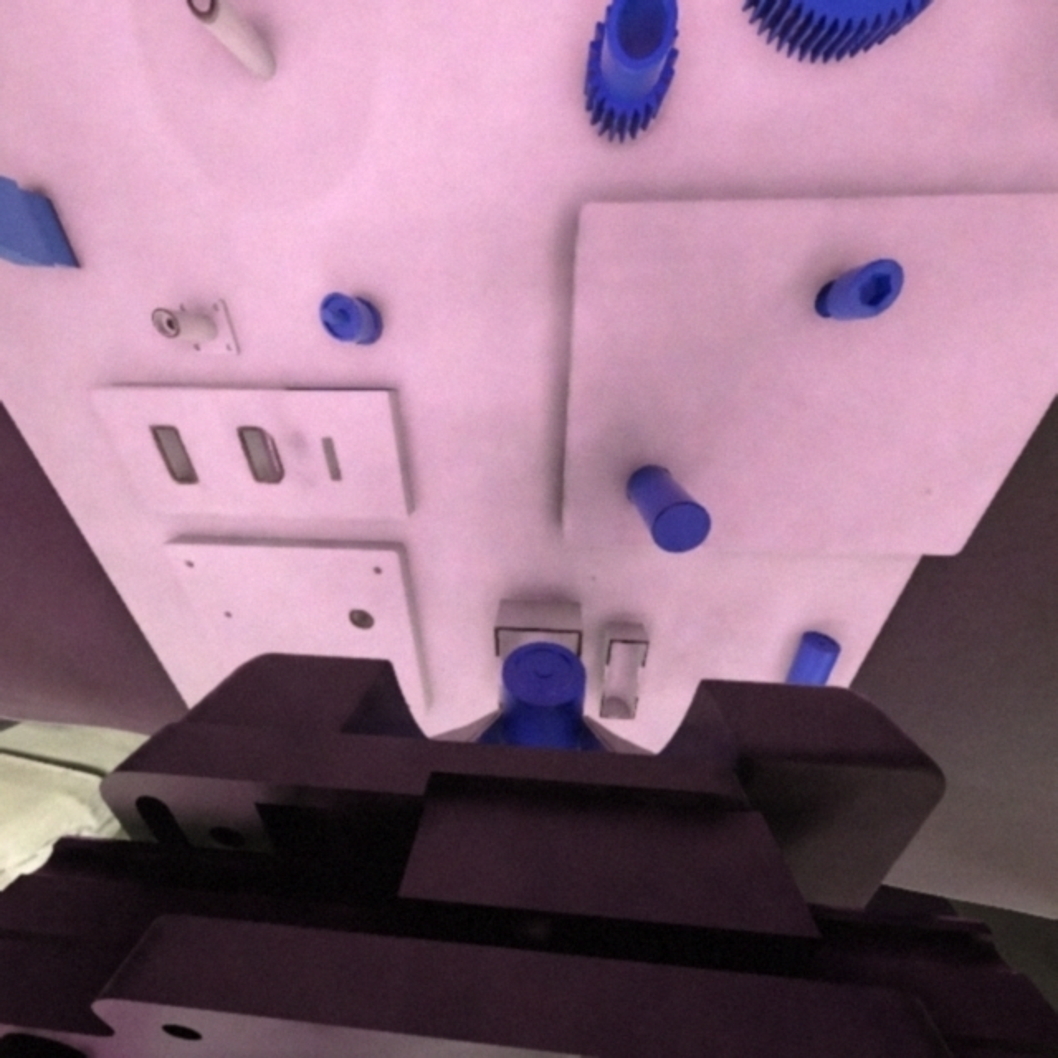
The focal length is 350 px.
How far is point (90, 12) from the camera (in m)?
0.10
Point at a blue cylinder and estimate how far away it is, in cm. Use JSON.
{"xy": [663, 516], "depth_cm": 9.6}
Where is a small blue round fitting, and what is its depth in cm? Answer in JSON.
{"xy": [356, 309], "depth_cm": 10.9}
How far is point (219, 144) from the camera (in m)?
0.11
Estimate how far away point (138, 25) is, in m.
0.10
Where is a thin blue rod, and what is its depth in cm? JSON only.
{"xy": [822, 658], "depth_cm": 15.8}
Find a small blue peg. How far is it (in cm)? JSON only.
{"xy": [835, 300], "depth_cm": 9.3}
